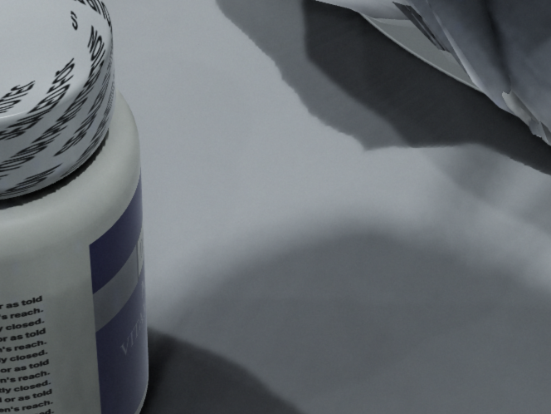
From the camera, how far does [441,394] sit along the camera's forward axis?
0.289 m

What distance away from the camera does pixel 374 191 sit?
0.325m

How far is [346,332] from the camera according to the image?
29.9cm

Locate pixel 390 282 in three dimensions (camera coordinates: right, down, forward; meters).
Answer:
(0.022, 0.015, 0.308)

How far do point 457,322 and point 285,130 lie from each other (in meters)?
0.062

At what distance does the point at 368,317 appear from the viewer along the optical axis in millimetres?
302

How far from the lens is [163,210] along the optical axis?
32.0cm

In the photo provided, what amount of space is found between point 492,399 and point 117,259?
0.269 ft

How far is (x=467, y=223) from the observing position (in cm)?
32.0

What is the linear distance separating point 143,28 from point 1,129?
14.8cm

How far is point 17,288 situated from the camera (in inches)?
9.20

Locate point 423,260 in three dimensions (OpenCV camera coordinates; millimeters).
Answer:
(29, 11, 312)

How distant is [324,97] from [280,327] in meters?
0.066

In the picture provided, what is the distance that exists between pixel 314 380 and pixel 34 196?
0.267 ft

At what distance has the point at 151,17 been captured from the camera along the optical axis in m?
0.363

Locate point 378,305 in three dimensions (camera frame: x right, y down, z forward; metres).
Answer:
(0.020, 0.019, 0.304)

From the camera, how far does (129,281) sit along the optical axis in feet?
0.831

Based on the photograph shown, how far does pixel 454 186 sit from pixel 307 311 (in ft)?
0.152
